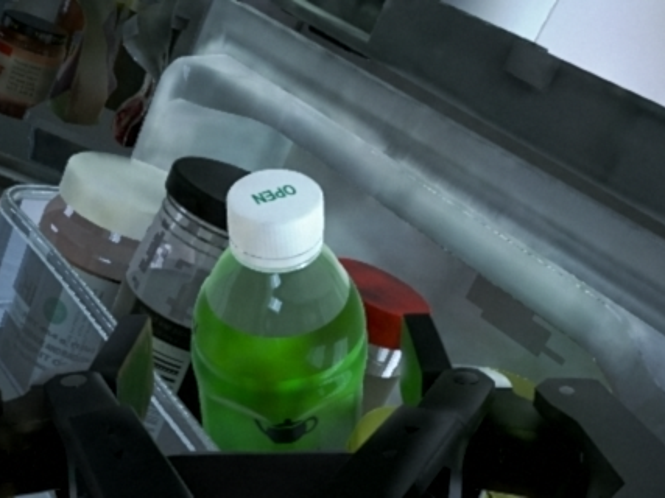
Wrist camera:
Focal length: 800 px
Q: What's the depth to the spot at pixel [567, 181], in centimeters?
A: It's about 45.4 cm away.
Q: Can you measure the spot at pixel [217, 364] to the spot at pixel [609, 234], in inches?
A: That's roughly 6.5 in.
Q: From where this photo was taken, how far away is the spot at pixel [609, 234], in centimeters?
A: It's about 32.1 cm away.
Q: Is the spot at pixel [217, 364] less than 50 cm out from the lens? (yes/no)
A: Yes.
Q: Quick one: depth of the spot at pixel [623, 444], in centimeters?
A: The depth is 13.6 cm.
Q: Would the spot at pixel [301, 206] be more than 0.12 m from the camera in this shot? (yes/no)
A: Yes.
